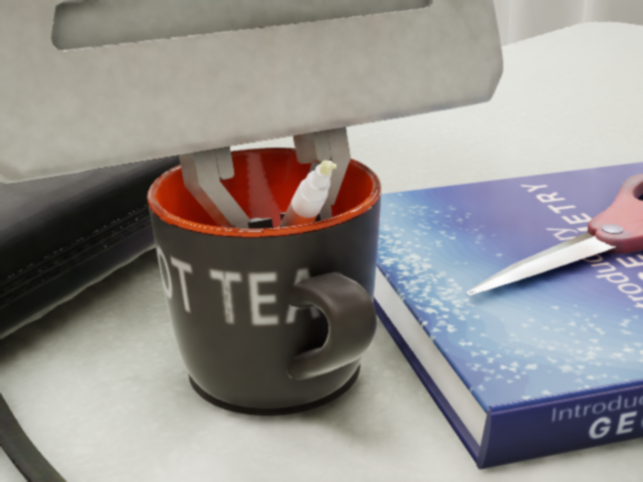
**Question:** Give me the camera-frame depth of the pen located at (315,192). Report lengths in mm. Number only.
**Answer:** 310

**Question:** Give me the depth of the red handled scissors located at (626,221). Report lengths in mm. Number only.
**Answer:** 441

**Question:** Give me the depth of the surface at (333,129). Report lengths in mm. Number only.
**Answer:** 351

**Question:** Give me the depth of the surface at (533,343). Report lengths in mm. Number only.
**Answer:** 359

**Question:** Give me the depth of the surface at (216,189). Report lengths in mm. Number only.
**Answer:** 334

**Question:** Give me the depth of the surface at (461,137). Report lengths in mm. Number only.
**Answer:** 664

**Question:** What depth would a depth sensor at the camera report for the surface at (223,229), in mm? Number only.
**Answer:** 318

